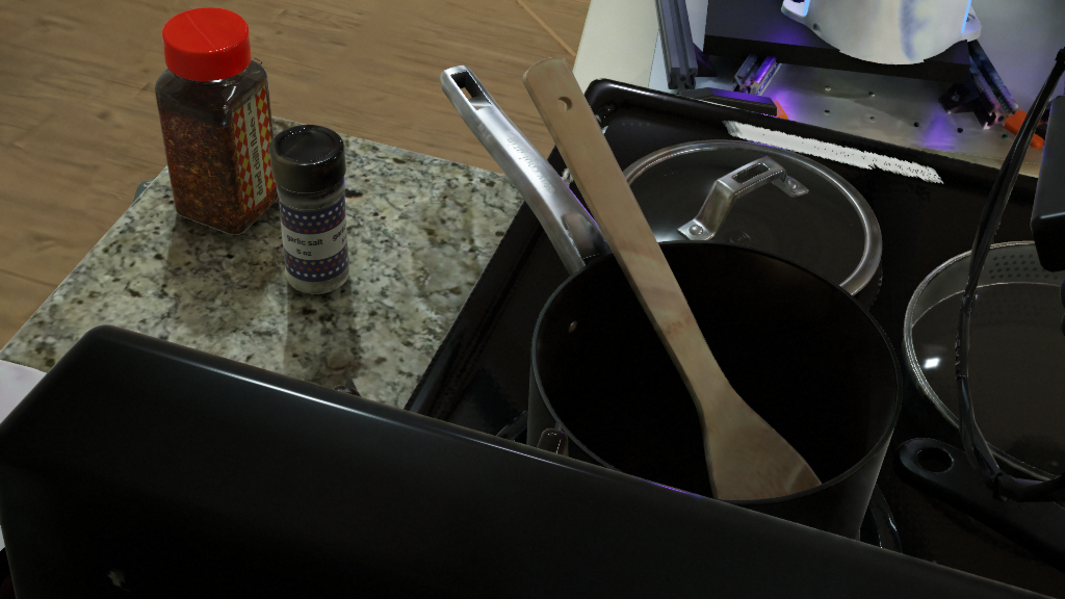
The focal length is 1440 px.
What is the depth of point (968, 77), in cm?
135.0
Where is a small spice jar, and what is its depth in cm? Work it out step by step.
Position in the image: (323, 212)
Endpoints: (283, 240), (347, 233)
Span in pixels = √((347 − 283)² + (240 − 233)²) = 64 px
True span ≈ 4.2 cm
Distance from the camera = focal length × true span ÷ span in pixels = 1440 × 4.2 ÷ 64 = 94.5 cm
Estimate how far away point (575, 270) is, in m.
0.758
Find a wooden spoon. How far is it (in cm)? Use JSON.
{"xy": [728, 434], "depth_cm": 72.4}
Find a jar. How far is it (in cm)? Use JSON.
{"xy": [233, 124], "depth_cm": 94.6}
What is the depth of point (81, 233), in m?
2.287
